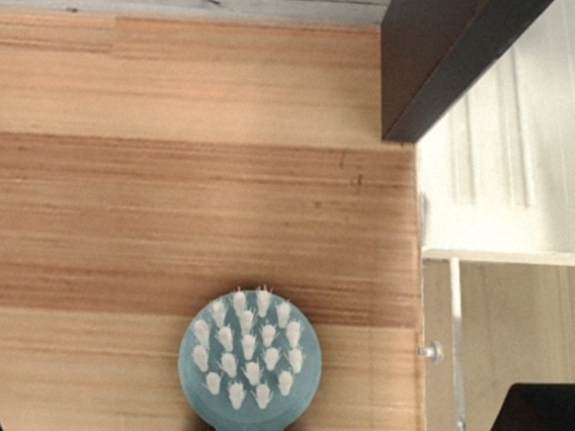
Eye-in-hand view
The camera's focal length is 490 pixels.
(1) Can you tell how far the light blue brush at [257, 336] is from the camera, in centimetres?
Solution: 15.0 centimetres
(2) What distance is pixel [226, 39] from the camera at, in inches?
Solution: 7.2 inches
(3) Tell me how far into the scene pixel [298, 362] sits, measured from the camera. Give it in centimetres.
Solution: 13.6 centimetres
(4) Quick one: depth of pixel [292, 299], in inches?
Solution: 6.5 inches
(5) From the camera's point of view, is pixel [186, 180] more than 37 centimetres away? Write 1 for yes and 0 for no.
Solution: 0
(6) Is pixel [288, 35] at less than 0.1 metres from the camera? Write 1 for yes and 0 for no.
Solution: 0
